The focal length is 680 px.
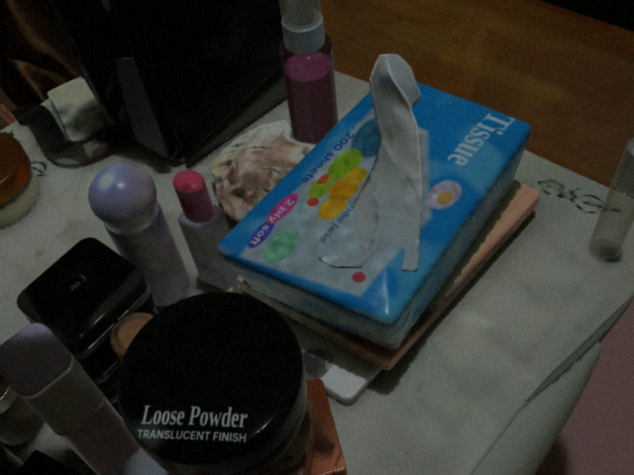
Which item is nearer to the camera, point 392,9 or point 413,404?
point 413,404

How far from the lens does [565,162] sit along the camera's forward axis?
1.053 metres

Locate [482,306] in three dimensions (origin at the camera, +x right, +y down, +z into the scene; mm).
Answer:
(107, 44, 440)

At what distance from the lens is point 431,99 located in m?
0.450

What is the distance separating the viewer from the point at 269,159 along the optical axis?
469 millimetres

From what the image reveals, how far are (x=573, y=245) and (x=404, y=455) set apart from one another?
0.188 metres

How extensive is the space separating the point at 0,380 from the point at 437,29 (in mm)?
1109

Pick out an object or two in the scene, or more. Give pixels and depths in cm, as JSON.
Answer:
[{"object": "small clear vial", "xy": [606, 231], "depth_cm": 43.2}, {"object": "black powder jar", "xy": [173, 384], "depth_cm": 26.2}, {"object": "blue tissue packet", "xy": [397, 156], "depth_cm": 39.6}]

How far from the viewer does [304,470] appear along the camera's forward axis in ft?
0.970

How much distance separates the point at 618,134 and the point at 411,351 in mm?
813

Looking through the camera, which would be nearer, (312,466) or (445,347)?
(312,466)

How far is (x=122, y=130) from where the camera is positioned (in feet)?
1.836

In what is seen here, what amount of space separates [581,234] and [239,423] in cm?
31.0

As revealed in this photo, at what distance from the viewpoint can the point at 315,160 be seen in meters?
0.424

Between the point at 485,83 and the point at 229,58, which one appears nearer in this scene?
the point at 229,58

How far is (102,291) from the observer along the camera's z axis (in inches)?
14.41

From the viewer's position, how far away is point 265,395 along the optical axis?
0.843ft

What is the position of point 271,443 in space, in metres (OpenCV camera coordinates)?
(-0.017, 0.078, 0.257)
